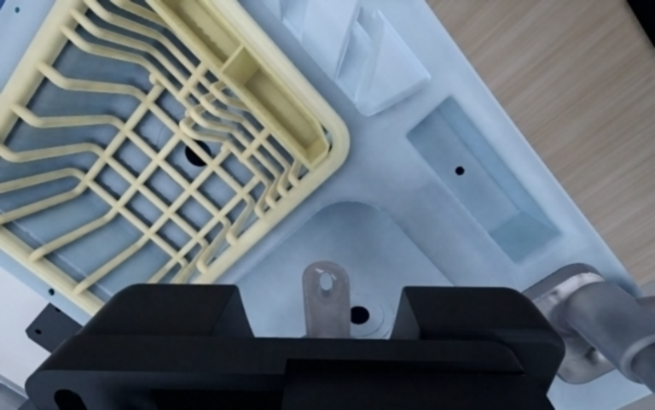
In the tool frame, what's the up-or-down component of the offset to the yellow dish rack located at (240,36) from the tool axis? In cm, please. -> up by 13.7 cm
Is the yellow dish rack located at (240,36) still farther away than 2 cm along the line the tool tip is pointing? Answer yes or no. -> yes
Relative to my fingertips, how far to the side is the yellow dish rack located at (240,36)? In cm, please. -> left by 3.7 cm
